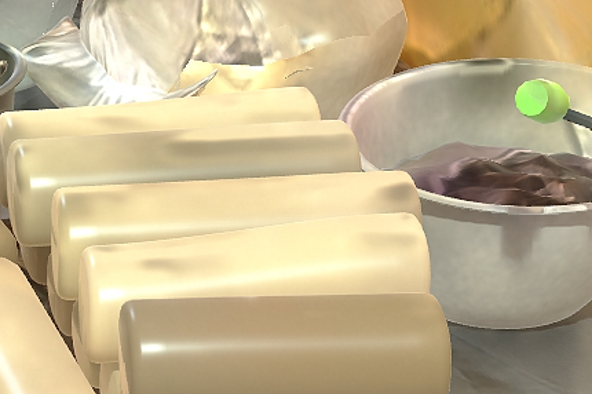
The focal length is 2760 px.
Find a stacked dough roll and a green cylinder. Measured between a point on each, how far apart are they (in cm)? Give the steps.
Stacked dough roll: at (209, 361), depth ~ 114.0 cm
Green cylinder: at (536, 108), depth ~ 124.6 cm
Gap in the image plane ~ 18.6 cm
Depth gap = 124.6 - 114.0 = 10.6 cm
Distance = sqrt(gap in the image plane**2 + depth gap**2) = sqrt(18.6**2 + 10.6**2) = 21.4 cm
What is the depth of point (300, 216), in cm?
125.7
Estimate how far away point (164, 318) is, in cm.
114.7
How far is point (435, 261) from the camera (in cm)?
141.3
